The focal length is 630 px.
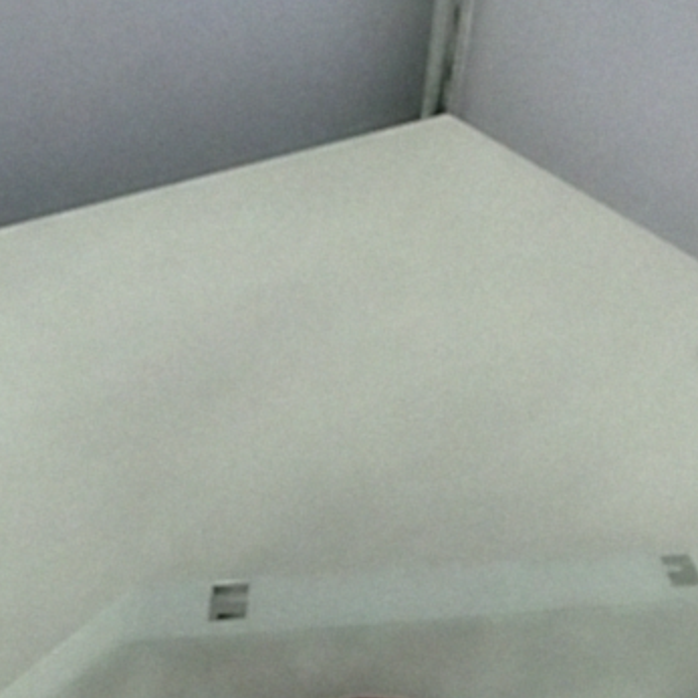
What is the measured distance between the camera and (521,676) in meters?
0.144

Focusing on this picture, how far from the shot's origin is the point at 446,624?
122 mm

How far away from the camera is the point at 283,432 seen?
248 millimetres

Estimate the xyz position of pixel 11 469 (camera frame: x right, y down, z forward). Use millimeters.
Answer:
(-112, 38, 237)

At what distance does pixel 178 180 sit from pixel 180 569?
27.4cm

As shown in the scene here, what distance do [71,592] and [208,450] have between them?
5.9 cm

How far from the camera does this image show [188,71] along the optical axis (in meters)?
0.370

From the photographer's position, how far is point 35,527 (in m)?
0.221

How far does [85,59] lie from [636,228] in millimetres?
319

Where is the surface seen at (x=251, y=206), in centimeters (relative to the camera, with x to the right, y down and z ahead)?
(-5.1, -8.3, 35.7)

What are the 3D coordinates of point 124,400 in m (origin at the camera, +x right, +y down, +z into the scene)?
(-0.083, 0.017, 0.258)

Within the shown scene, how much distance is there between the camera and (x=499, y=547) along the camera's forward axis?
0.215 meters

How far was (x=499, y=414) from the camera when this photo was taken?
255mm

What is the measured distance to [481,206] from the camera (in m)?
0.366

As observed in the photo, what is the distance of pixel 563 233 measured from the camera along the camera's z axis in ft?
1.144

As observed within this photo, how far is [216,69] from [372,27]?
11.4 cm
